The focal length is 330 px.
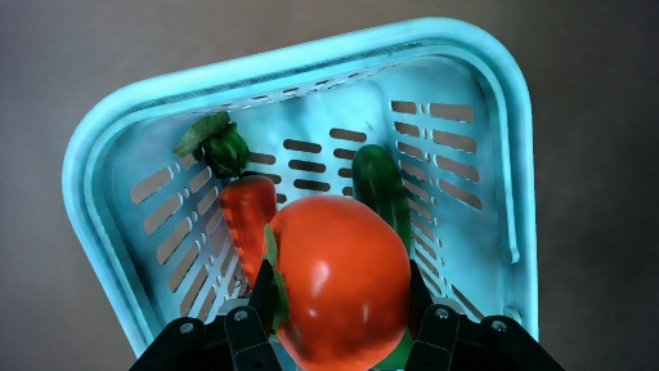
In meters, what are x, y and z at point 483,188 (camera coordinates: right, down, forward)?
(0.080, 0.002, 0.173)

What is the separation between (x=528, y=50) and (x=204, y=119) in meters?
0.278

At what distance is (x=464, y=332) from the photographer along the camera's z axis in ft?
0.402

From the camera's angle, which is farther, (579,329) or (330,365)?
(579,329)

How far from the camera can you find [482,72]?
0.140 metres

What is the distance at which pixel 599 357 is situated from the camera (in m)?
0.410

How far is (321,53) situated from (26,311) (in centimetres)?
35.8

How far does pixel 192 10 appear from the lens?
0.820 feet

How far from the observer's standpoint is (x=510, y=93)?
14.3 centimetres

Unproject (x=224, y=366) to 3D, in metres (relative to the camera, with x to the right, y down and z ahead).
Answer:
(-0.038, 0.066, 0.121)

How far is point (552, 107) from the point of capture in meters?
0.310

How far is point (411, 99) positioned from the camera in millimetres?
229

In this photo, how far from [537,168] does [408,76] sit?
20.4cm

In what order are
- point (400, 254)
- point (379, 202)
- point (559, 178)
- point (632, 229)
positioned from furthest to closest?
point (632, 229) > point (559, 178) > point (379, 202) > point (400, 254)

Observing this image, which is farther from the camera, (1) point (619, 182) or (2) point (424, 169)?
(1) point (619, 182)

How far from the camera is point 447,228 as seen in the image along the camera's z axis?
0.228 meters

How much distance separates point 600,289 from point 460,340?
1.228ft
